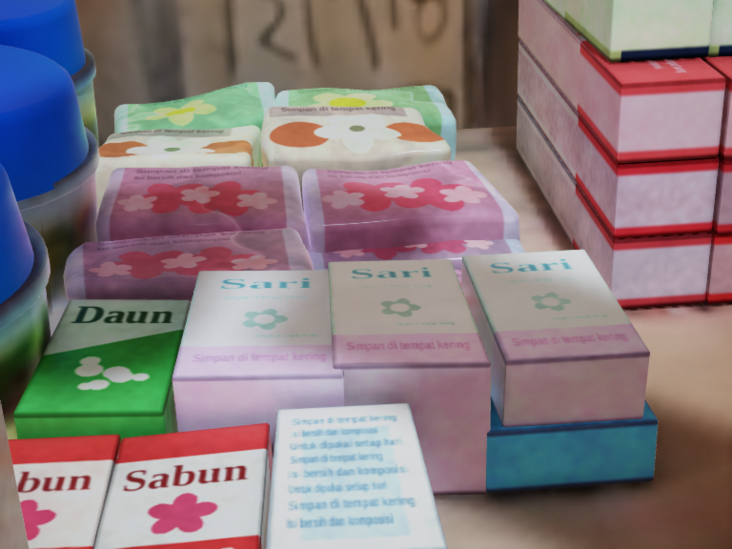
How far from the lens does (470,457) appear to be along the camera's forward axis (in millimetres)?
400

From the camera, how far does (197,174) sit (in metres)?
0.58

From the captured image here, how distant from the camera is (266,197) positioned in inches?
21.60

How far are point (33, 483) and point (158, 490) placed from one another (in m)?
0.04

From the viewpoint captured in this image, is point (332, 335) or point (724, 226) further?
point (724, 226)

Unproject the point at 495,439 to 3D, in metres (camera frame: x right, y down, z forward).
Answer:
(0.044, 0.056, 0.396)

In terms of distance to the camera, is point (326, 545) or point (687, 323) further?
point (687, 323)

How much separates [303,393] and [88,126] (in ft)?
0.95

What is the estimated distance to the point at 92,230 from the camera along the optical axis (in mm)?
527

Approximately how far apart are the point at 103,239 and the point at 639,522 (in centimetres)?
27.0

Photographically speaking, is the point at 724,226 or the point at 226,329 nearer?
the point at 226,329

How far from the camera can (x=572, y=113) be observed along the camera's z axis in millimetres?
567

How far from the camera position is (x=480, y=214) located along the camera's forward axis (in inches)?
21.22

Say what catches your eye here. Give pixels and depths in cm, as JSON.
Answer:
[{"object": "red white box", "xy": [663, 194], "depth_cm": 50.1}, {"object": "pink flowered packet", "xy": [368, 207], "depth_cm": 54.2}, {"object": "white pink box", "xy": [538, 336], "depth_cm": 39.8}]

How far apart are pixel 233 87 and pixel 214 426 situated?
1.142ft

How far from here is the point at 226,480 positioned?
0.35 meters

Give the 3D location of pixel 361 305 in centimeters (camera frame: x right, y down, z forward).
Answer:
(-0.2, 1.1, 42.0)

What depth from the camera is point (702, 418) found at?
446 mm
